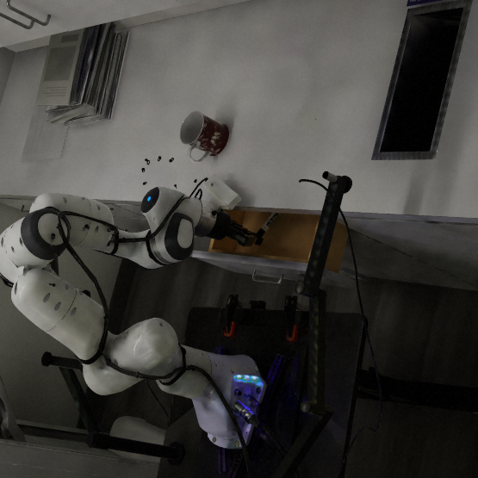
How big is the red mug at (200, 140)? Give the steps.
Physical span ≈ 12.1 cm
Edges: (191, 161), (211, 118)
Span in pixels = √((211 − 191)² + (161 − 118)²) = 47 px
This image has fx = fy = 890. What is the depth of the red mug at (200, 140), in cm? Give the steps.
Depth = focal length × physical span / span in pixels = 890 × 12.1 / 47 = 229.1 cm
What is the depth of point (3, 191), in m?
3.217
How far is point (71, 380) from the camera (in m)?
2.287
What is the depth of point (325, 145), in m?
2.035
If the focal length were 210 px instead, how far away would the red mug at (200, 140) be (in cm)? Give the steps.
Depth = focal length × physical span / span in pixels = 210 × 12.1 / 47 = 54.1 cm
